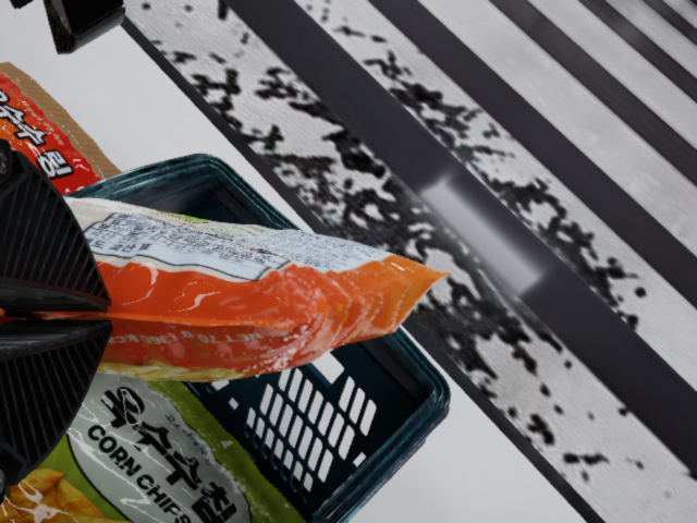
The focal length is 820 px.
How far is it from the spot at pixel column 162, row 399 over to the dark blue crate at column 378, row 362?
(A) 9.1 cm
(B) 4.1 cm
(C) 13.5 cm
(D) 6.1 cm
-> (C)
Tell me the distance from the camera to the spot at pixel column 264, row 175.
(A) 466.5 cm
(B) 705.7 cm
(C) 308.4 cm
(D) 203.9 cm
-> (D)
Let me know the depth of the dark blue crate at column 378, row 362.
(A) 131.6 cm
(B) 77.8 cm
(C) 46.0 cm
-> (C)
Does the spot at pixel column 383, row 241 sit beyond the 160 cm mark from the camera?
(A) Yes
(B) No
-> (A)
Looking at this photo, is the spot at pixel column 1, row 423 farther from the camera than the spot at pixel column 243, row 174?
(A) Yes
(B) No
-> (B)
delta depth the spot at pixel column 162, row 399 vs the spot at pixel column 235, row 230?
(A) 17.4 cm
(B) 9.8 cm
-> (A)
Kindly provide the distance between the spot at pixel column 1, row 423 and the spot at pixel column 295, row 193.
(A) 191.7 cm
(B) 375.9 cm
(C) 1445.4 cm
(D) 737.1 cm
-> (A)
